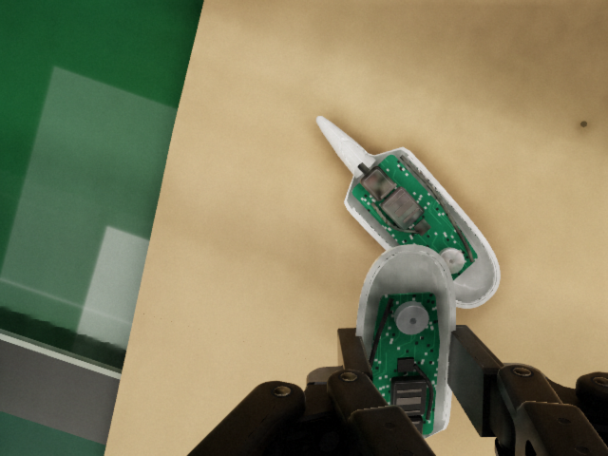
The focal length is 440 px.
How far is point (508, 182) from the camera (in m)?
0.204
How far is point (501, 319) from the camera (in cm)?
21.2
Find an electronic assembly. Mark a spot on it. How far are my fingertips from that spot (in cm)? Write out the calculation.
Where the fingertips would meet: at (400, 349), depth ~ 16.8 cm
Electronic assembly: at (417, 216), depth ~ 19.1 cm
Ahead = object depth - fingertip depth = 19.1 - 16.8 = 2.3 cm
Right of the fingertips ~ 1.2 cm
Down from the fingertips ~ -5.2 cm
Distance = sqrt(ahead**2 + right**2 + down**2) = sqrt(2.3**2 + 1.2**2 + (-5.2)**2) = 5.8 cm
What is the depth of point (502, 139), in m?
0.201
